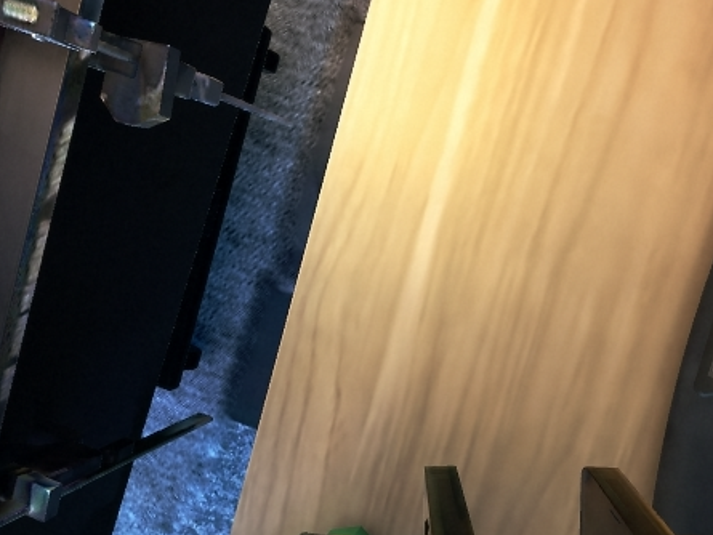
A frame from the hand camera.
Prompt: Is point (656, 446) nearer to the camera than point (21, 481), or the other way round?
Response: Point (656, 446).

Prompt: distance from camera to point (334, 452)? Answer in centimetres. Roughly is fine.
Response: About 35 cm.

Prompt: Estimate how far from the lens point (0, 140) is. Answer in centimetres. Roughly is fine.
Response: About 38 cm.

Prompt: What depth does the camera see point (367, 414) at? Answer in centimetres. Roughly is fine.
Response: About 34 cm.

